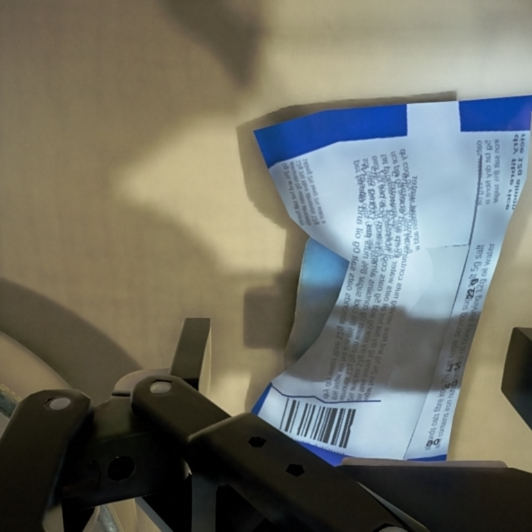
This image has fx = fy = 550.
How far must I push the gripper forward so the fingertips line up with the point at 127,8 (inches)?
0.3 in forward.
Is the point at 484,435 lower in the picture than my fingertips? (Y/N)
Y.
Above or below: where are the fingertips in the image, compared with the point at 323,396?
In the image, the fingertips are above the point at 323,396.
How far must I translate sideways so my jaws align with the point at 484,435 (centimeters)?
5.2 cm right to line up with the point at 484,435.
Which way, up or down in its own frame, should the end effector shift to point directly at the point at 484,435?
In the tool frame, pointing straight at the point at 484,435 requires the gripper to move down.
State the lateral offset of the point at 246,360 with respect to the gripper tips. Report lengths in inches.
Approximately 1.3 in left.
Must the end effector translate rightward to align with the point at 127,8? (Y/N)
N.
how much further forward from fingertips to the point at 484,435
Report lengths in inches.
Still 0.4 in.
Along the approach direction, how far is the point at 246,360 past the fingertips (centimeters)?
Close to 0.9 cm.
